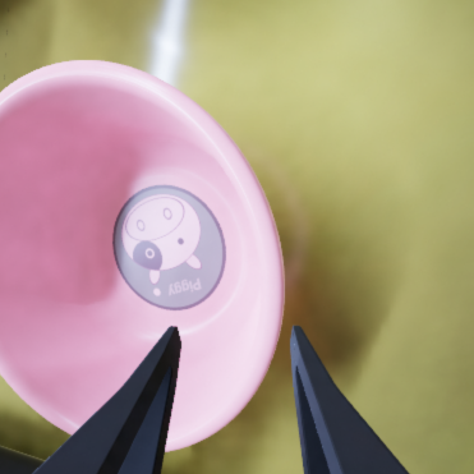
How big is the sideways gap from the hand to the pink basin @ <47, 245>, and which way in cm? left 23.7
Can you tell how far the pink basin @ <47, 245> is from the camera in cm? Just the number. 32.1
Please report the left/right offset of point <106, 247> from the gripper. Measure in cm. left 18.3
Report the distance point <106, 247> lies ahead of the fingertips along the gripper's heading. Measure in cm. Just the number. 20.7
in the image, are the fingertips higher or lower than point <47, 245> lower
